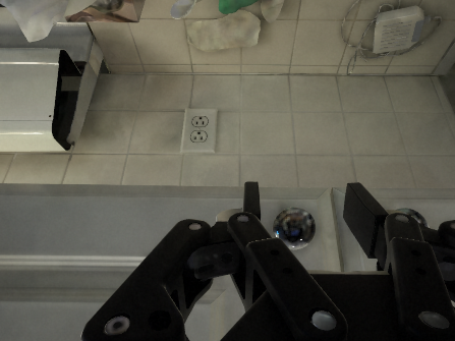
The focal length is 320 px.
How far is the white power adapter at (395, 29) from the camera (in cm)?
58.6
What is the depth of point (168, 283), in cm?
9.3
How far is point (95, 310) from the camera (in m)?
0.202
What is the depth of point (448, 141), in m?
0.650
